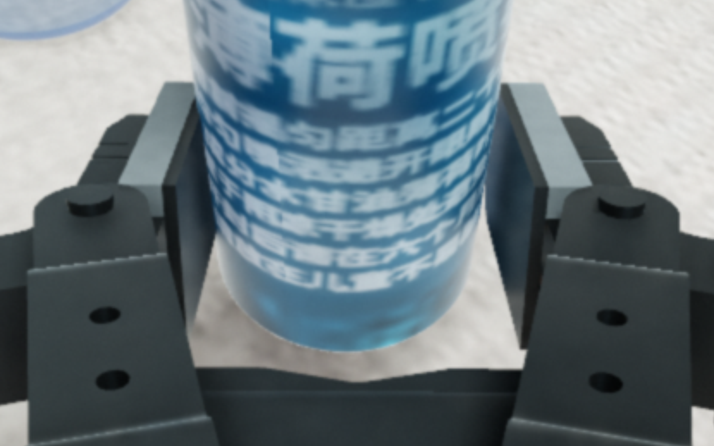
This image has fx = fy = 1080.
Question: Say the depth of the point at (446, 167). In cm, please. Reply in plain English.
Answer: From the lens, the point at (446, 167) is about 13.4cm away.

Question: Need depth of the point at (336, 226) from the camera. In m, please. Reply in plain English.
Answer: The z-distance from the camera to the point at (336, 226) is 0.136m.

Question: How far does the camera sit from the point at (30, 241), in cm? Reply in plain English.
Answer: The depth of the point at (30, 241) is 11.8cm.

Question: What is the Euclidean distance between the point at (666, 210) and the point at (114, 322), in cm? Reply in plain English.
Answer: Going straight from the point at (666, 210) to the point at (114, 322) covers 6.0cm.

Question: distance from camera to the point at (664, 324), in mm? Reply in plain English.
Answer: The distance between the lens and the point at (664, 324) is 86mm.

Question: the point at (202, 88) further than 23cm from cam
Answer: No.

